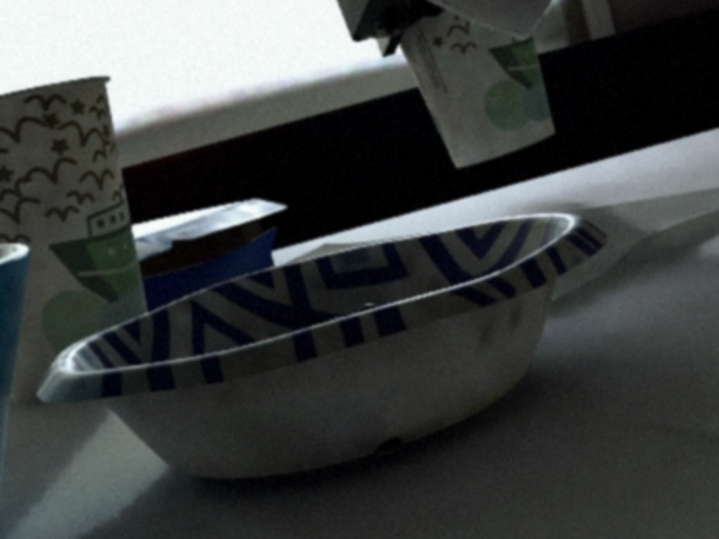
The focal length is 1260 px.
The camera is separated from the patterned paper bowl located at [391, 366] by 0.274 metres.
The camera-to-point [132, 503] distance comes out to 0.310 metres.
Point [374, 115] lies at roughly 1.391 metres from the camera.
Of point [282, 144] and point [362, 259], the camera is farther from point [282, 144].
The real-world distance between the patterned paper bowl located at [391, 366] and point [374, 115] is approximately 1.133 metres.
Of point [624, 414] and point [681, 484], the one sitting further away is point [624, 414].
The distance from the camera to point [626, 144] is 1.397 metres.
